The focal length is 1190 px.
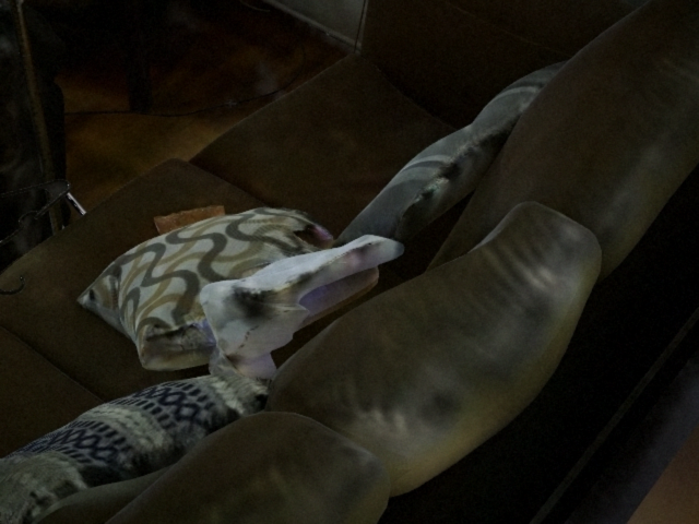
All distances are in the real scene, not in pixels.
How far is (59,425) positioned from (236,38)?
5.949ft

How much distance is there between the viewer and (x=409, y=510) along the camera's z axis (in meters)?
1.648

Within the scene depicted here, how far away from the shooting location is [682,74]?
6.816 feet

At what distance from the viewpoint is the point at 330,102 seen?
2632mm

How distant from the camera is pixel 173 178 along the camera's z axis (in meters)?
2.433

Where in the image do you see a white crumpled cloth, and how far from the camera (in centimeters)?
(237, 312), 174.9 centimeters

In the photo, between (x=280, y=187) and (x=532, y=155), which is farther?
(x=280, y=187)

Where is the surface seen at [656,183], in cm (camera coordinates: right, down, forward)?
(49.6, -12.6, 192.6)

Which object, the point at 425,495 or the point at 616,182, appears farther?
the point at 616,182

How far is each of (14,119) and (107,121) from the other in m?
0.900

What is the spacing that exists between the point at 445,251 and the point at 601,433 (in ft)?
1.750

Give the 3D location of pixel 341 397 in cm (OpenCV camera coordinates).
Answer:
(-1.1, 18.0, 158.0)

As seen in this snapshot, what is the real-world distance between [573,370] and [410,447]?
50.1 cm

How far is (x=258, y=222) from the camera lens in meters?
2.040

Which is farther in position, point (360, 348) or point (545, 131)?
point (545, 131)

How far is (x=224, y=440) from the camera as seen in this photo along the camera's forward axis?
1.543 metres

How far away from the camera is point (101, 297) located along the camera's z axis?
2.142 metres

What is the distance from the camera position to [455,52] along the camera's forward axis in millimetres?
2633
